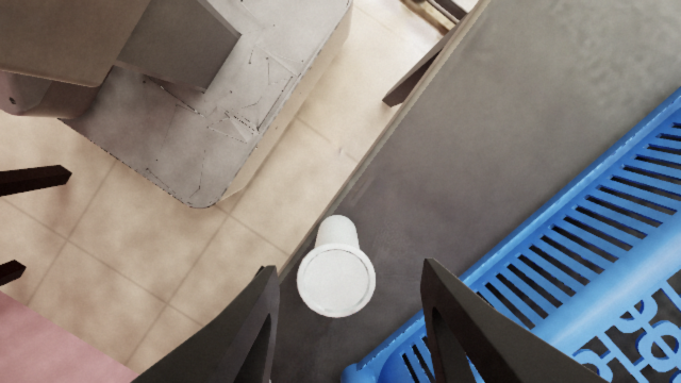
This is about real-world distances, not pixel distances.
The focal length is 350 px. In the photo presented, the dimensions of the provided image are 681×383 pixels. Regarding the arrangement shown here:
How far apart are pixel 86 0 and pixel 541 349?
353 mm

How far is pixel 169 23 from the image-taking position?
15.79 inches

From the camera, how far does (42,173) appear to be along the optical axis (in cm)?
79.6

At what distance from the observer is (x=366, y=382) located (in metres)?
0.20

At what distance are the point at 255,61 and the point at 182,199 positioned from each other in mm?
283

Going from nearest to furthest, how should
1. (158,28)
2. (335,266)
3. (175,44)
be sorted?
(335,266) → (158,28) → (175,44)

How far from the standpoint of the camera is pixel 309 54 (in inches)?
23.51

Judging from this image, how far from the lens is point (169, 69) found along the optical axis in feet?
1.52

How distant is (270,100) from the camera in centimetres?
60.9

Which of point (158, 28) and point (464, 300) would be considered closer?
point (464, 300)

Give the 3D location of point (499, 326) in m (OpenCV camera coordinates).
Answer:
(0.032, 0.027, 0.070)

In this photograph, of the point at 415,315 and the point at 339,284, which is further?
the point at 415,315

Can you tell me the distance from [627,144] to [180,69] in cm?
50.5

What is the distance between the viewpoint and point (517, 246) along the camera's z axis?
0.20 meters

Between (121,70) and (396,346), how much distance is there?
2.112 ft

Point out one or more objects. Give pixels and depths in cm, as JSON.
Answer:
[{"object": "white plastic cylinder", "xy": [338, 289], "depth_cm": 13.7}, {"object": "blue plastic tray", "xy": [566, 326], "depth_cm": 14.8}]

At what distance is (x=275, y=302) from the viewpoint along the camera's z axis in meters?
0.11

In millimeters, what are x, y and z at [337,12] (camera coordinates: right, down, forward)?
(-4, -303, 585)
